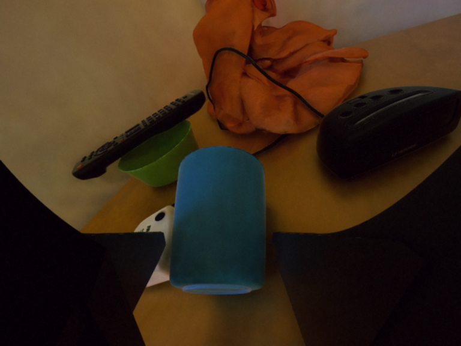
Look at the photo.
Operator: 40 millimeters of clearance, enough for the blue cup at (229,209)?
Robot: no
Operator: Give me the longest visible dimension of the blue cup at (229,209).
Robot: roughly 97 millimeters
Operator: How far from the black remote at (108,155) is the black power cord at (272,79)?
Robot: roughly 237 millimeters
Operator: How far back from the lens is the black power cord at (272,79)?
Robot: roughly 218 millimeters
